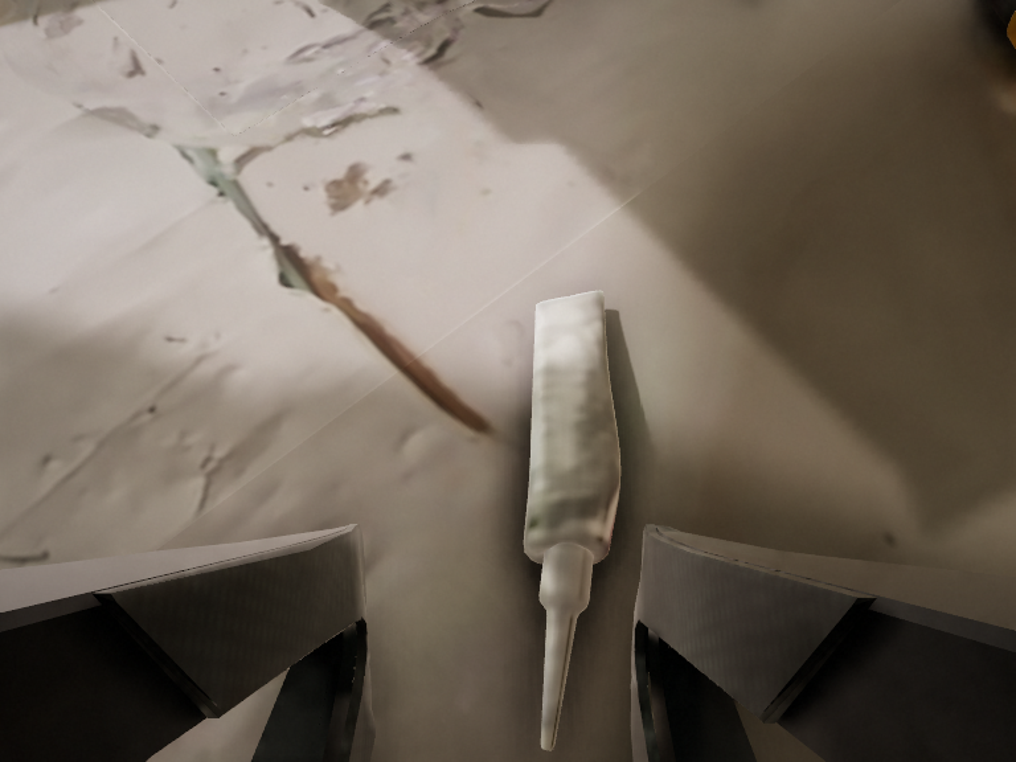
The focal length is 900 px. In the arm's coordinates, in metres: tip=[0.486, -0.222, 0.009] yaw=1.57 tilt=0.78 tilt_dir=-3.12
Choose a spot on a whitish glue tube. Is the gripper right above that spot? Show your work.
Whitish glue tube: pixel (562, 480)
Going straight down, the gripper lands at: (505, 655)
Offset right in the image ≈ 0.008 m
Offset up in the image ≈ 0.022 m
Image right, in the arm's axes = (cos(yaw), sin(yaw)) = (cos(1.57), sin(1.57)) = (0.001, 1.000)
Image up, in the arm's axes = (-sin(yaw), cos(yaw)) = (-1.000, 0.001)
Move = offset right × image right + offset up × image up = 0.008 × (0.001, 1.000) + 0.022 × (-1.000, 0.001) = (-0.022, 0.008) m
Target = tip + move = (0.486, -0.222) + (-0.022, 0.008) = (0.464, -0.214) m
Length of the move = √((-0.022)² + 0.008²) = 0.023 m
Lined up (within 0.02 m)? 0.023 ≥ 0.02, so no
